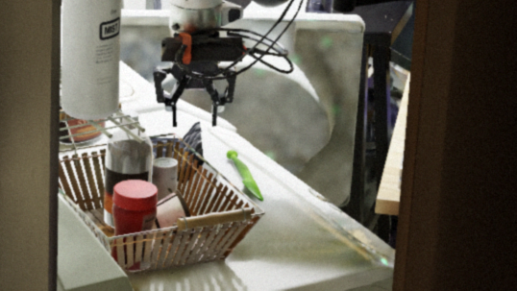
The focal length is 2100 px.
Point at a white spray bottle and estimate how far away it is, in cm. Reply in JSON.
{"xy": [88, 22], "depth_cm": 284.0}
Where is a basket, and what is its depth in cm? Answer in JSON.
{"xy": [196, 255], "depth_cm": 317.0}
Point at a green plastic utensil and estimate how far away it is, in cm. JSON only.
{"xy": [252, 185], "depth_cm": 344.1}
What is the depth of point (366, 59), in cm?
484.1
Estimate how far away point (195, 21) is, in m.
3.431
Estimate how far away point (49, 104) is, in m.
2.409
